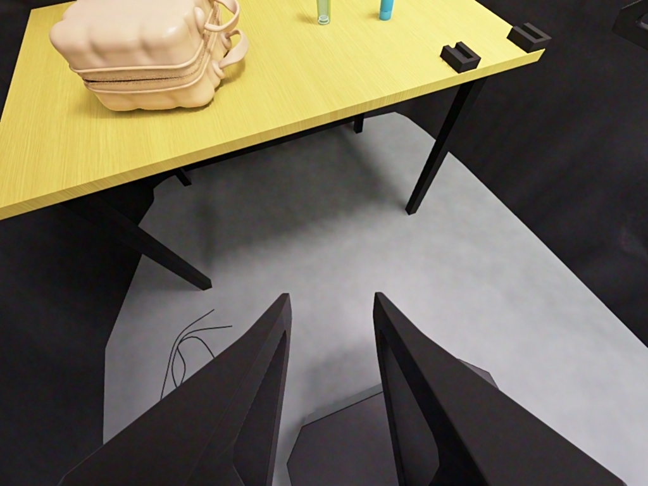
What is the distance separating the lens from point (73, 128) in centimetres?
51.9

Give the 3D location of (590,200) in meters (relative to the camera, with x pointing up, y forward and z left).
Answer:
(0.160, 0.952, -0.997)

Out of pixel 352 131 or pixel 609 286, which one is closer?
pixel 609 286

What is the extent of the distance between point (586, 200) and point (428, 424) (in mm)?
1347

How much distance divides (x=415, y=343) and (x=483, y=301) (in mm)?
1210

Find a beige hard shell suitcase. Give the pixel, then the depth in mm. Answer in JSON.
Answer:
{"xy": [123, 54], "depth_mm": 426}

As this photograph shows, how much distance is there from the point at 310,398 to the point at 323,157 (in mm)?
1176

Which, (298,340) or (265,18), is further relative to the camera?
(298,340)

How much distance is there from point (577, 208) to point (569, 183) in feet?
0.34

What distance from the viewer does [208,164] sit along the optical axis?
1.45 meters

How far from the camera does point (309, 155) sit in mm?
1463

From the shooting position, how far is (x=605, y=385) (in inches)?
36.29

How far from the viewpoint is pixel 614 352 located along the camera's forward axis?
0.97 meters

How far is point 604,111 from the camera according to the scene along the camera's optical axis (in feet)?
2.71

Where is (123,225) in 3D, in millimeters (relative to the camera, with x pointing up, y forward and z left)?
(44, 651, 514)

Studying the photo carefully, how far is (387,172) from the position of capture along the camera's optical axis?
139.1 centimetres

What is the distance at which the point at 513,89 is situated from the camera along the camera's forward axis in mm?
1034

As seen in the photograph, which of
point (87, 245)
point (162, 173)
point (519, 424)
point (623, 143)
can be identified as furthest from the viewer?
point (162, 173)
